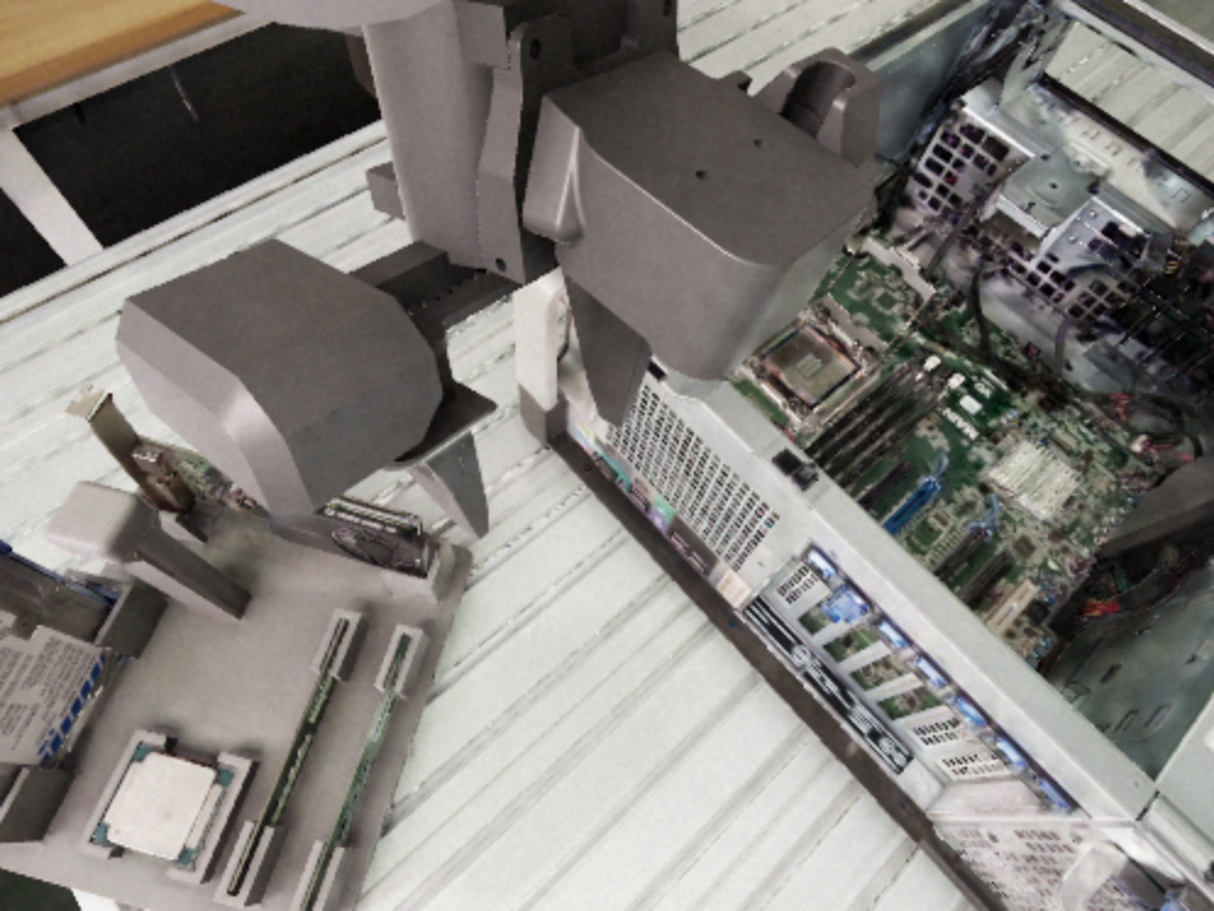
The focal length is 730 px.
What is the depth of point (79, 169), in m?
1.654
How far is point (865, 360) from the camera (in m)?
0.518
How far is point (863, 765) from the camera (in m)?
0.406
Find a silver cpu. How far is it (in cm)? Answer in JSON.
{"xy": [159, 787], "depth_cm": 37.2}
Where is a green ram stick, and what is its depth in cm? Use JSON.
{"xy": [318, 699], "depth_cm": 39.0}
